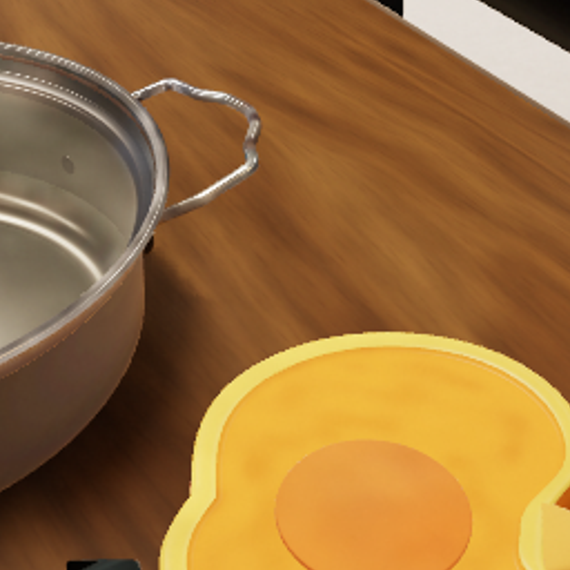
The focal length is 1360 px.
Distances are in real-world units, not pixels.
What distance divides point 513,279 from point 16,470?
8.7cm

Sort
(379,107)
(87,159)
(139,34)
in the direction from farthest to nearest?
(139,34)
(379,107)
(87,159)

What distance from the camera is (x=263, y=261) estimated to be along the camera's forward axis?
0.23 meters

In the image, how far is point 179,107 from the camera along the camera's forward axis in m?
0.28

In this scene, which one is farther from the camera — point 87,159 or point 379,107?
point 379,107

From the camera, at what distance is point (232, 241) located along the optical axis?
9.35 inches

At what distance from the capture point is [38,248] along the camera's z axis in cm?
23.6

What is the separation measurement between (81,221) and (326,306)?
0.05 m

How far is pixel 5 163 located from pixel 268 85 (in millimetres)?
63

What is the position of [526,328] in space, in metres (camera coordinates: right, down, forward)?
(0.038, 0.007, 0.216)

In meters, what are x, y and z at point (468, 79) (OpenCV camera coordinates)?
(0.038, -0.043, 0.281)

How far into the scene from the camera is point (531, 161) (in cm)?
25.5

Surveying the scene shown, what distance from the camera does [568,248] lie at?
0.762 ft

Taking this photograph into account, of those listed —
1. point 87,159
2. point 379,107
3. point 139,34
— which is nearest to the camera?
point 87,159

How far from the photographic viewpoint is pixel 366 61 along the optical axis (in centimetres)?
28.8

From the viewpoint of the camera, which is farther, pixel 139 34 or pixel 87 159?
pixel 139 34

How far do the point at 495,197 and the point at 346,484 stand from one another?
10.6 cm

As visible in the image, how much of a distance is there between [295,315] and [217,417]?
2.50 inches

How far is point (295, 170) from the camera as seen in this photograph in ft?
0.84

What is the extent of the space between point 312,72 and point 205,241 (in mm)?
63

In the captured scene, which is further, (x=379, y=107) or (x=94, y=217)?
(x=379, y=107)

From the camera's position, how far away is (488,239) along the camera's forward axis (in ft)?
0.77

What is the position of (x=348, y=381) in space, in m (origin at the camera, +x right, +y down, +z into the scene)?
(0.008, 0.012, 0.166)
